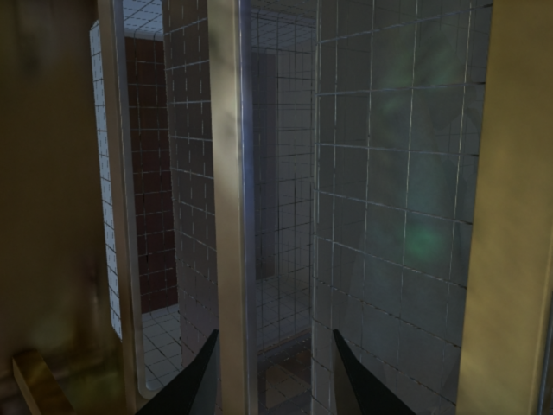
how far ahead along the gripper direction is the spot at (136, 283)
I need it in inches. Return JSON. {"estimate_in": 12.7}
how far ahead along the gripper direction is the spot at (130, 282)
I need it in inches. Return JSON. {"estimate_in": 12.6}
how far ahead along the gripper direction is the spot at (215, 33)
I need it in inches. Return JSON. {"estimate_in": 6.4}
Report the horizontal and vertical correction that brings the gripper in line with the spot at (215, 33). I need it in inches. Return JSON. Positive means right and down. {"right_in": -1.8, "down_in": -6.5}
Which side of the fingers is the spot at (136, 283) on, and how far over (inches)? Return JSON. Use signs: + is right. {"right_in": -6.8}
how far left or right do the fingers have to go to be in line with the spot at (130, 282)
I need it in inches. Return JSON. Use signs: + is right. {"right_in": -7.1}
